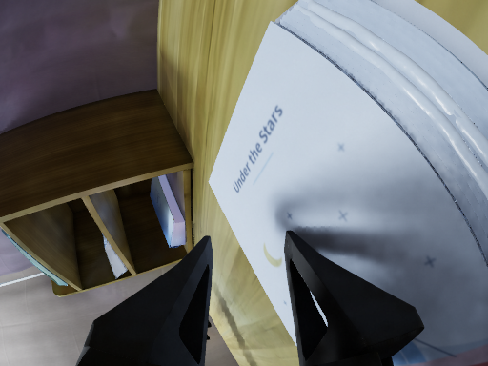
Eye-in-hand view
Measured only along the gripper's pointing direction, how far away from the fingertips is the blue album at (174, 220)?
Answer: about 24.0 centimetres
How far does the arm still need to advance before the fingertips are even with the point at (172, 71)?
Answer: about 27.1 centimetres
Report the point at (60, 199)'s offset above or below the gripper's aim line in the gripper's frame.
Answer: down: 4.5 centimetres
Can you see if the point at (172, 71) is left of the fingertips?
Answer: yes
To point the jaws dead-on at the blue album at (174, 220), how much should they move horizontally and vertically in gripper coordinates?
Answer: left: 13.0 centimetres, then down: 17.1 centimetres
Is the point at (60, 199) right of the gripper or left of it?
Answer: left
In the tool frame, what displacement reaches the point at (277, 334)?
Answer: right: 3.9 centimetres, then down: 18.7 centimetres, then forward: 2.8 centimetres
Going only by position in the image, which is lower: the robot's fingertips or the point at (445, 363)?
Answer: the point at (445, 363)
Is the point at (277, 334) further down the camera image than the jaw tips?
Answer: yes
